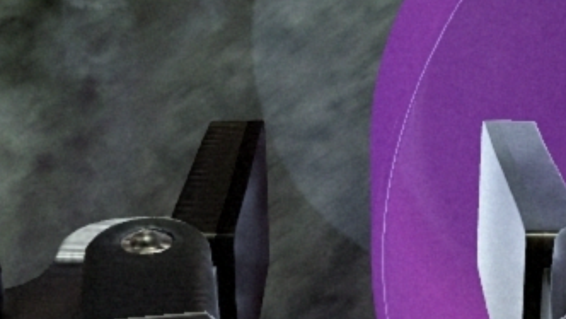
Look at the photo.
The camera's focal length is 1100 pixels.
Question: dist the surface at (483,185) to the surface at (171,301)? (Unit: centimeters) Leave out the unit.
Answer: 6.2

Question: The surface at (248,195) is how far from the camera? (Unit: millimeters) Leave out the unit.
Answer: 124

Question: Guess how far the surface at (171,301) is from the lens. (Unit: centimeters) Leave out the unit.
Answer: 9.2

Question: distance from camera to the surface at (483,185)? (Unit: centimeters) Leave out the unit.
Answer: 14.3

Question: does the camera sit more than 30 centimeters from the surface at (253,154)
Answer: no

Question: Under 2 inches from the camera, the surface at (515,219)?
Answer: no

